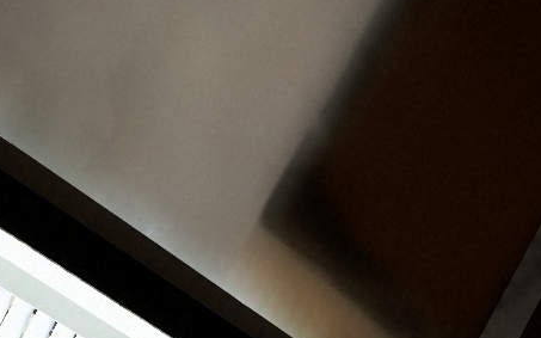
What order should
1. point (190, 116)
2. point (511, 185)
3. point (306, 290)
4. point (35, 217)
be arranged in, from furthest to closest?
point (511, 185), point (306, 290), point (190, 116), point (35, 217)

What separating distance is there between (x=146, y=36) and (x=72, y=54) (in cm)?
12.5

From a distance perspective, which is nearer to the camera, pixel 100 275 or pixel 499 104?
pixel 100 275

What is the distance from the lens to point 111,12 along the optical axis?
10.106ft

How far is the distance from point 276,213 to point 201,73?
276mm

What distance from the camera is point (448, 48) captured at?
11.636 feet

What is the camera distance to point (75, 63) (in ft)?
10.039

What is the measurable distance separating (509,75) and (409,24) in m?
0.258

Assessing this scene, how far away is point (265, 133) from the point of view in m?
3.327

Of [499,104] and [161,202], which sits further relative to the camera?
[499,104]

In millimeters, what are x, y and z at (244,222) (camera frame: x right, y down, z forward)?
(-37, 77, 3340)

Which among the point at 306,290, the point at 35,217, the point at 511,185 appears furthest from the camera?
the point at 511,185

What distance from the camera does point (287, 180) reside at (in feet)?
11.087

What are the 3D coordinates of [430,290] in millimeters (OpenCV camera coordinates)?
(250, 190, 3654)

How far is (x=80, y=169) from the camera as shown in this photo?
3.109m

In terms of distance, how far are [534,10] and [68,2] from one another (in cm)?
92.6

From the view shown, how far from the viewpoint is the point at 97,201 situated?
314.2cm

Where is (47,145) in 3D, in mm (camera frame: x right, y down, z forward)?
(-292, -31, 3060)

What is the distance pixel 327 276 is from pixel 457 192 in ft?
0.940

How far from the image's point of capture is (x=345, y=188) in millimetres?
3467

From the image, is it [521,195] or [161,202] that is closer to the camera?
[161,202]

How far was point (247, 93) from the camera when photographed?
3284mm

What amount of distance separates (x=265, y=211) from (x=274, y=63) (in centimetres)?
21.9
